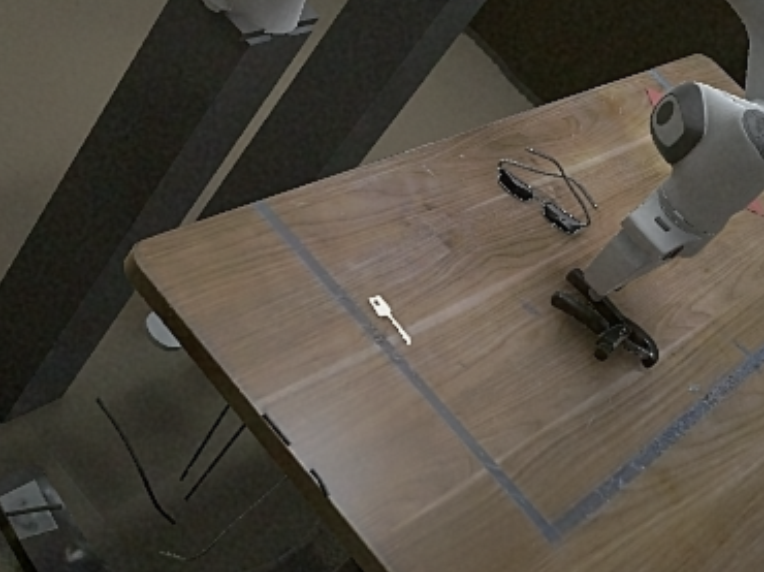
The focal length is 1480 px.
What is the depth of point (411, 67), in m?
2.415
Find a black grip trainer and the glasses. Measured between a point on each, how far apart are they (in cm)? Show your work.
Black grip trainer: pixel (606, 335), depth ≈ 180.3 cm
Glasses: pixel (508, 184), depth ≈ 197.4 cm
Gap across the image ≈ 20.4 cm
Depth gap = 197.4 − 180.3 = 17.1 cm
Straight-line distance = √(gap across the image² + depth gap²) = √(20.4² + 17.1²) = 26.6 cm
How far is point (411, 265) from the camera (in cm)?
174.9
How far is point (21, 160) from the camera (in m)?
2.928
